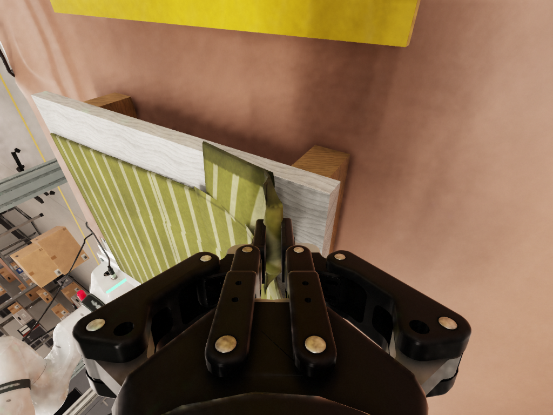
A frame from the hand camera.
Q1. For the spot at (436,223) and the spot at (290,2), which is farther from the camera? Return JSON.
A1. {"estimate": "spot at (436,223)"}

Q2. For the spot at (442,153) and the spot at (69,315), which is farther from the camera? Return JSON.
A2. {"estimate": "spot at (69,315)"}

Q3. For the spot at (230,342) and the spot at (355,286), which is farther from the camera? Return JSON.
A3. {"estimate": "spot at (355,286)"}

Q4. In this picture, how far from the camera is the spot at (111,4)? Give it in meters. Return JSON.
A4. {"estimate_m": 0.260}

